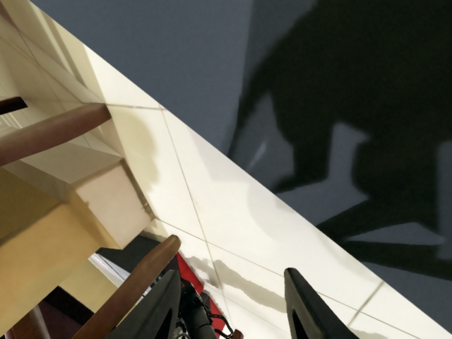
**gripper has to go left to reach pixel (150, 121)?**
yep

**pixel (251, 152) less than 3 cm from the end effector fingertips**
nope

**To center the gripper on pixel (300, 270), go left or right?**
right

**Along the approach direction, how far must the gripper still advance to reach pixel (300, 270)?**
0.164 m

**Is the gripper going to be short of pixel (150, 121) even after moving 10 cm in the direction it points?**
yep

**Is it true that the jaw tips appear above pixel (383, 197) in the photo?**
nope

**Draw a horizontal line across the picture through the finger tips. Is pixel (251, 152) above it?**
yep

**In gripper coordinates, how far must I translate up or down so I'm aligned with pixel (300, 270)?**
down 0.190 m

